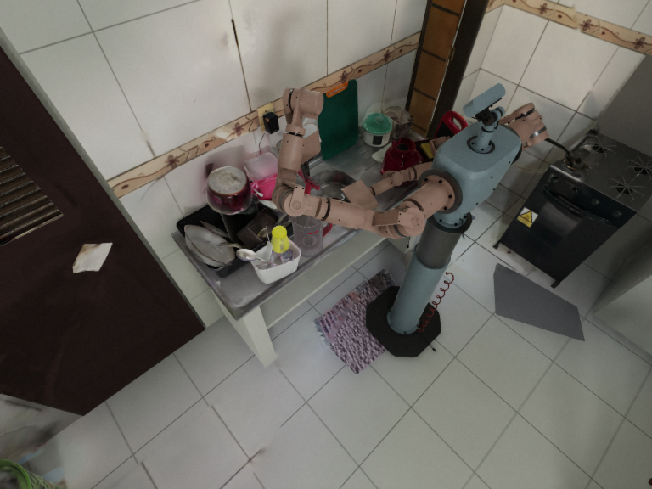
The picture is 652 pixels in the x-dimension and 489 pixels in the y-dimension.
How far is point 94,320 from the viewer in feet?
5.329

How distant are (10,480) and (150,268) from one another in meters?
1.072

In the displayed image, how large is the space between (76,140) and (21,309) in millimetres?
704

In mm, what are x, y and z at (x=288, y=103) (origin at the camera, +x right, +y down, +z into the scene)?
(-105, -393, 986)

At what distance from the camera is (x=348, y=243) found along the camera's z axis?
7.360 feet

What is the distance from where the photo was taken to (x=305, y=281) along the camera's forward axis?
2.081 m

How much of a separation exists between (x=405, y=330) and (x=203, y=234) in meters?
1.386

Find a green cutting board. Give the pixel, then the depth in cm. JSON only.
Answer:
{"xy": [330, 129], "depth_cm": 186.3}

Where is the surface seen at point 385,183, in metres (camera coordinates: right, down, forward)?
(0.251, -0.258, 1.506)

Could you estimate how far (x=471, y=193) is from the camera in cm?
115.5

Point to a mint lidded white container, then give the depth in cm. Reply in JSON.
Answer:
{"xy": [379, 137], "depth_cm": 197.8}

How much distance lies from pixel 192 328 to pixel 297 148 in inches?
64.63

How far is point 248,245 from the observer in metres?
1.542

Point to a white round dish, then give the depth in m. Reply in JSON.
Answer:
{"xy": [213, 255], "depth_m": 1.537}

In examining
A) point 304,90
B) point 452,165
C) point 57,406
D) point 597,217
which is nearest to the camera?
point 304,90

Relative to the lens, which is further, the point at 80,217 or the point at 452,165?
the point at 80,217

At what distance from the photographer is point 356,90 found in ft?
6.014

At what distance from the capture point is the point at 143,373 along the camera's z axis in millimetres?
2157

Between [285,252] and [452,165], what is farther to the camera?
[285,252]

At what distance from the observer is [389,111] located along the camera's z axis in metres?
2.103
